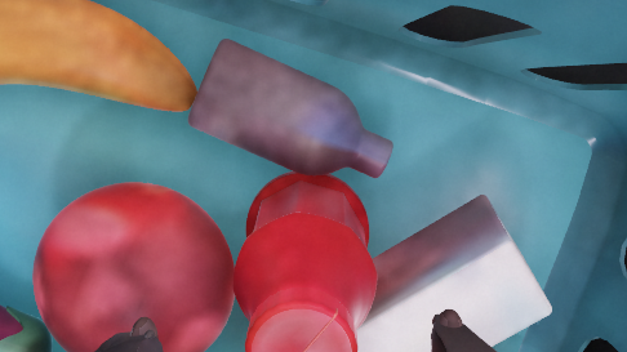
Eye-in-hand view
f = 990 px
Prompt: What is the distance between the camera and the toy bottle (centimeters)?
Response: 21.3 centimeters

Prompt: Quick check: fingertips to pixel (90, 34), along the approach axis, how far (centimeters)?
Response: 6.4 centimeters

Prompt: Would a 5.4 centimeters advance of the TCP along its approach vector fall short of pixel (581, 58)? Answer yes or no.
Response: No

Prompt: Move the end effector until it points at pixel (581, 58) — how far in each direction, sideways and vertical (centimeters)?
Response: Right 5.0 centimeters and up 4.5 centimeters

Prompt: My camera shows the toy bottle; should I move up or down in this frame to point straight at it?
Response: Up

